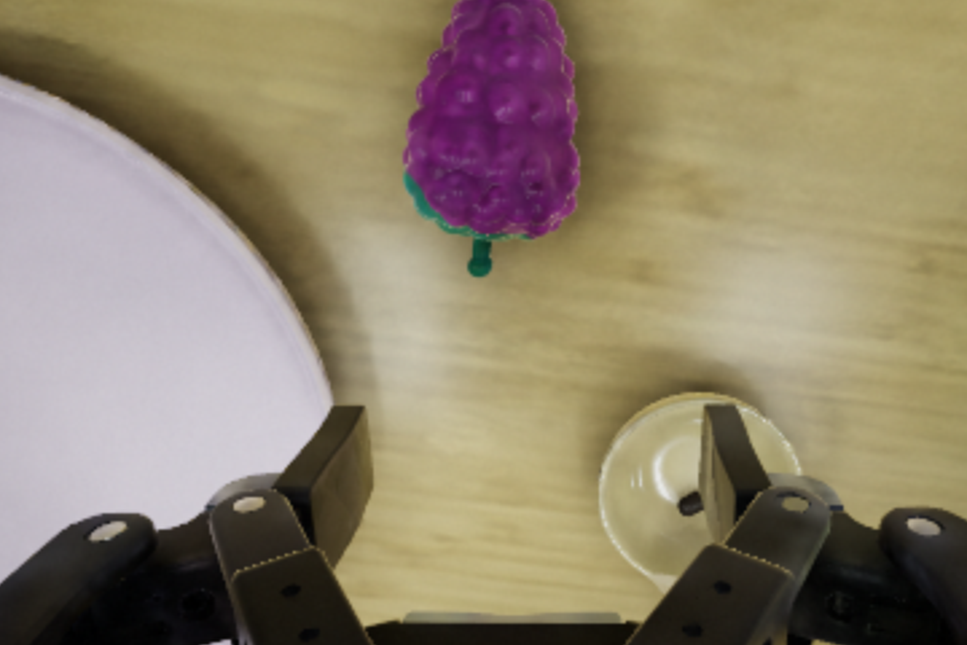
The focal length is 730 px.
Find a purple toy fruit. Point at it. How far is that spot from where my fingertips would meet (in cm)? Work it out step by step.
Where the fingertips would meet: pixel (537, 428), depth: about 17.2 cm
Purple toy fruit: pixel (484, 135), depth: about 17.9 cm
Forward = object depth - fingertip depth = 17.9 - 17.2 = 0.7 cm
Right of the fingertips: about -1.3 cm
Down from the fingertips: about -7.1 cm
Total distance = sqrt(forward^2 + right^2 + down^2) = sqrt(0.7^2 + (-1.3)^2 + (-7.1)^2) = 7.3 cm
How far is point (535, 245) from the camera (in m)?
0.230
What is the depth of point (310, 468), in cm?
13.2
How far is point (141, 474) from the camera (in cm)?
25.4
